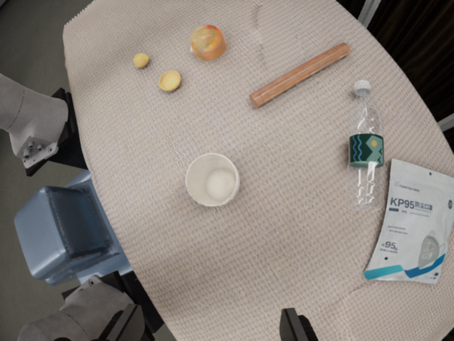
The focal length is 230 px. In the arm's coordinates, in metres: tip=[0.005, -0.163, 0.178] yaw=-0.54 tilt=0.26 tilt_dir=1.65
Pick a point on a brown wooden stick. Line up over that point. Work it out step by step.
Brown wooden stick: pixel (294, 75)
Where the gripper would land: (245, 244)
Offset right in the picture ~ 0.097 m
Offset up in the picture ~ 0.297 m
Picture right, in the arm's axes = (cos(yaw), sin(yaw)) = (cos(-0.54), sin(-0.54)) = (0.858, -0.514)
Picture up, in the arm's axes = (-sin(yaw), cos(yaw)) = (0.514, 0.858)
Move = offset right * picture right + offset up * picture up = 0.097 * (0.858, -0.514) + 0.297 * (0.514, 0.858) = (0.236, 0.205) m
Target = tip + move = (0.005, -0.163) + (0.236, 0.205) = (0.241, 0.042) m
Distance to move = sqrt(0.236**2 + 0.205**2) = 0.313 m
Lined up already (within 0.02 m)? 0.313 >= 0.02, so no
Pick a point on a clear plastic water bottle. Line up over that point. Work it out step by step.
Clear plastic water bottle: pixel (362, 192)
Where the gripper would land: (245, 244)
Offset right in the picture ~ 0.184 m
Offset up in the picture ~ 0.084 m
Picture right, in the arm's axes = (cos(yaw), sin(yaw)) = (cos(-0.54), sin(-0.54)) = (0.858, -0.514)
Picture up, in the arm's axes = (-sin(yaw), cos(yaw)) = (0.514, 0.858)
Move = offset right * picture right + offset up * picture up = 0.184 * (0.858, -0.514) + 0.084 * (0.514, 0.858) = (0.201, -0.023) m
Target = tip + move = (0.005, -0.163) + (0.201, -0.023) = (0.206, -0.186) m
Distance to move = sqrt(0.201**2 + (-0.023)**2) = 0.202 m
Lined up already (within 0.02 m)? 0.202 >= 0.02, so no
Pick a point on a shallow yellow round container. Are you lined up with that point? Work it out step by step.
Shallow yellow round container: pixel (169, 79)
Where the gripper would land: (245, 244)
Offset right in the picture ~ -0.150 m
Offset up in the picture ~ 0.325 m
Picture right, in the arm's axes = (cos(yaw), sin(yaw)) = (cos(-0.54), sin(-0.54)) = (0.858, -0.514)
Picture up, in the arm's axes = (-sin(yaw), cos(yaw)) = (0.514, 0.858)
Move = offset right * picture right + offset up * picture up = -0.150 * (0.858, -0.514) + 0.325 * (0.514, 0.858) = (0.038, 0.356) m
Target = tip + move = (0.005, -0.163) + (0.038, 0.356) = (0.043, 0.193) m
Distance to move = sqrt(0.038**2 + 0.356**2) = 0.358 m
Lined up (within 0.02 m)? 0.358 >= 0.02, so no
